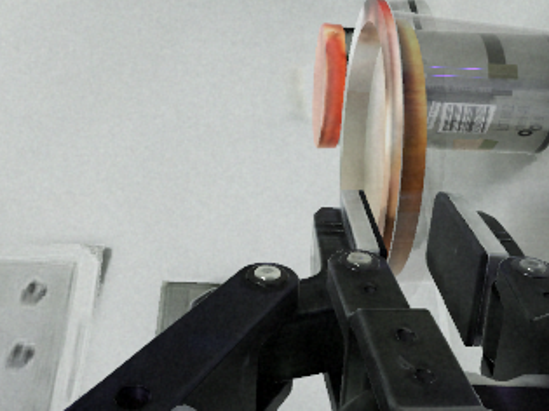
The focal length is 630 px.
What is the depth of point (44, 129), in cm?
65.5
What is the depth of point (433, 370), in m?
0.085
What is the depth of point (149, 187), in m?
0.621
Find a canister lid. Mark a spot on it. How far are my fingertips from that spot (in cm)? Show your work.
Where the fingertips would meet: pixel (393, 223), depth: about 16.9 cm
Canister lid: pixel (332, 56), depth: about 35.3 cm
Ahead = object depth - fingertip depth = 35.3 - 16.9 = 18.4 cm
Right of the fingertips: about 0.5 cm
Down from the fingertips: about -7.4 cm
Straight-line distance = sqrt(ahead^2 + right^2 + down^2) = sqrt(18.4^2 + 0.5^2 + (-7.4)^2) = 19.8 cm
